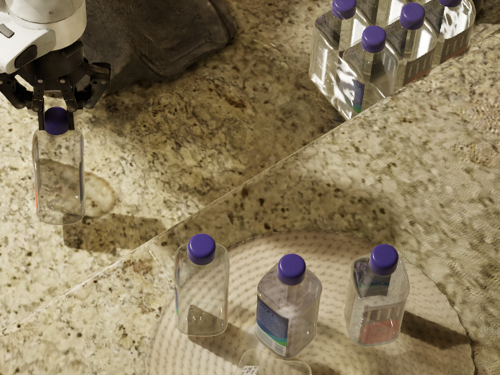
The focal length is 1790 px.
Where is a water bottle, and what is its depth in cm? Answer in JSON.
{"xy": [194, 301], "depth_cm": 200.6}
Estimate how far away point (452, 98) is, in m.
2.274
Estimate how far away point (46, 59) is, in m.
1.998
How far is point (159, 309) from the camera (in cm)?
211.4
